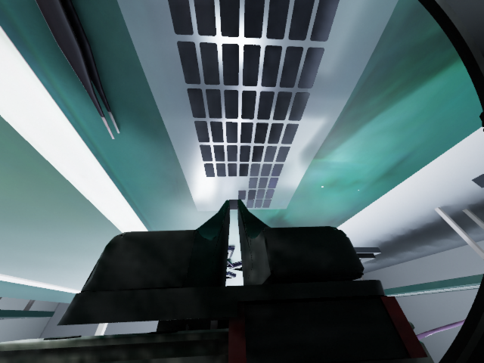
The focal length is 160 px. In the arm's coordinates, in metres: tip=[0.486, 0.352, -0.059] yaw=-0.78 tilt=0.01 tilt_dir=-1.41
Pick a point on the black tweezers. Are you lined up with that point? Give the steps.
Black tweezers: pixel (72, 40)
Where the gripper would land: (232, 182)
Offset right in the image ≈ -0.069 m
Offset up in the image ≈ 0.108 m
Image right, in the arm's axes = (cos(yaw), sin(yaw)) = (cos(-0.78), sin(-0.78)) = (0.711, -0.703)
Image up, in the arm's axes = (-sin(yaw), cos(yaw)) = (0.703, 0.711)
Move = offset right · image right + offset up · image up = -0.069 · (0.711, -0.703) + 0.108 · (0.703, 0.711) = (0.027, 0.125) m
Goal = tip + move = (0.486, 0.352) + (0.027, 0.125) = (0.513, 0.477) m
Length of the move = √(0.027² + 0.125²) = 0.128 m
Lined up (within 0.02 m)? 0.128 ≥ 0.02, so no
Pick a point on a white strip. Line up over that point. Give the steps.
White strip: pixel (16, 83)
Where the gripper would land: (232, 182)
Offset right in the image ≈ -0.120 m
Offset up in the image ≈ 0.088 m
Image right, in the arm's axes = (cos(yaw), sin(yaw)) = (cos(-0.78), sin(-0.78)) = (0.711, -0.703)
Image up, in the arm's axes = (-sin(yaw), cos(yaw)) = (0.703, 0.711)
Move = offset right · image right + offset up · image up = -0.120 · (0.711, -0.703) + 0.088 · (0.703, 0.711) = (-0.023, 0.147) m
Goal = tip + move = (0.486, 0.352) + (-0.023, 0.147) = (0.463, 0.499) m
Length of the move = √((-0.023)² + 0.147²) = 0.149 m
Lined up to begin with (within 0.02 m)? 0.149 ≥ 0.02, so no
